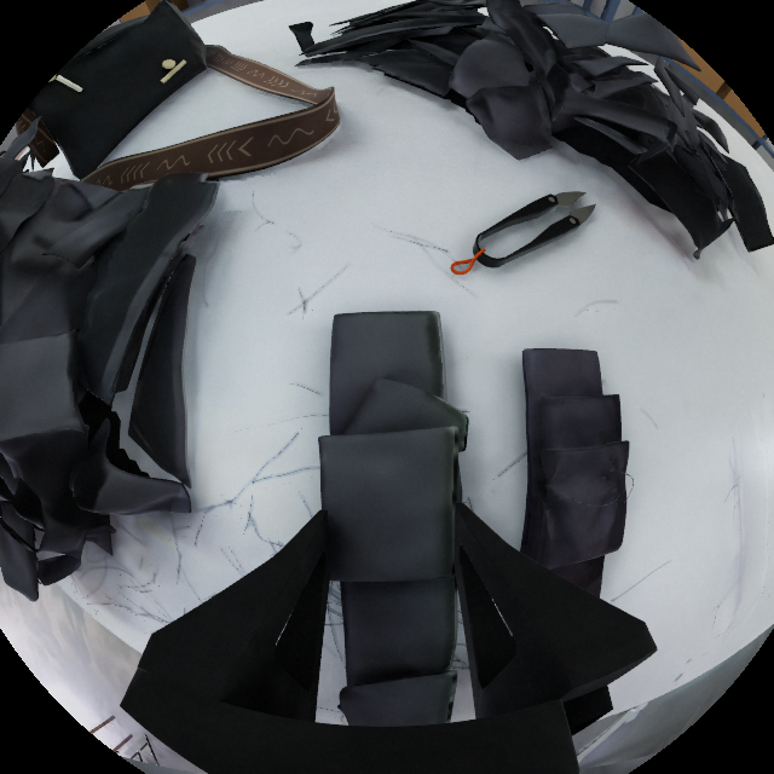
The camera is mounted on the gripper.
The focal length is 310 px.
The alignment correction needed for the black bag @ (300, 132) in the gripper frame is 5 centimetres to the left and 17 centimetres up.
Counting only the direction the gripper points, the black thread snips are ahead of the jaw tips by 8 centimetres.
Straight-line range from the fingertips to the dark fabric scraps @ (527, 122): 25 centimetres.
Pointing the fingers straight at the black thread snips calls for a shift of 10 centimetres to the right and 11 centimetres up.
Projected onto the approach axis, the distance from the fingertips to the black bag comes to 11 centimetres.
